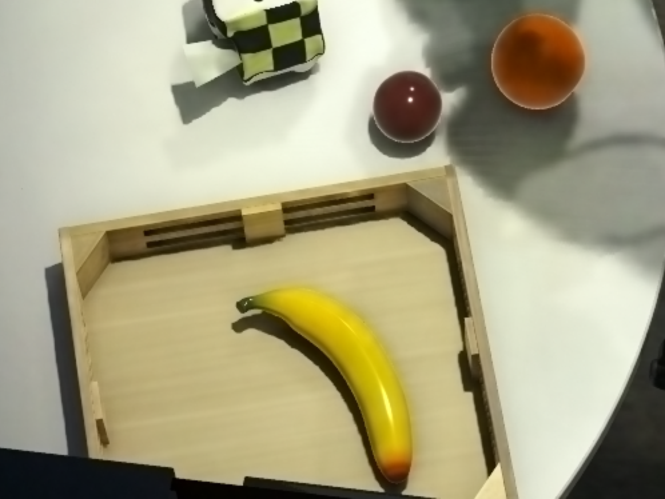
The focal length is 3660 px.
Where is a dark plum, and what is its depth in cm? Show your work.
Pixel: (397, 98)
Opposite edges: (407, 71), (407, 142)
Apparent size = 142 − 71 = 71 px
True size ≈ 5.5 cm
Distance = focal length × true size / apparent size = 3660 × 5.5 / 71 = 283.5 cm
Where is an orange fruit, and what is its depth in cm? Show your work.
Pixel: (556, 67)
Opposite edges: (504, 94), (570, 28)
Apparent size = √((570 − 504)² + (94 − 28)²) = 93 px
True size ≈ 7.2 cm
Distance = focal length × true size / apparent size = 3660 × 7.2 / 93 = 283.4 cm
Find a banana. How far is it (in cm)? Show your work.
Pixel: (354, 350)
Opposite edges: (277, 289), (412, 442)
Apparent size = √((412 − 277)² + (442 − 289)²) = 204 px
True size ≈ 15.5 cm
Distance = focal length × true size / apparent size = 3660 × 15.5 / 204 = 278.1 cm
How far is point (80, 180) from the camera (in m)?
2.797
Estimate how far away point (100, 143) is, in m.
2.812
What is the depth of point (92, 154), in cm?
280.8
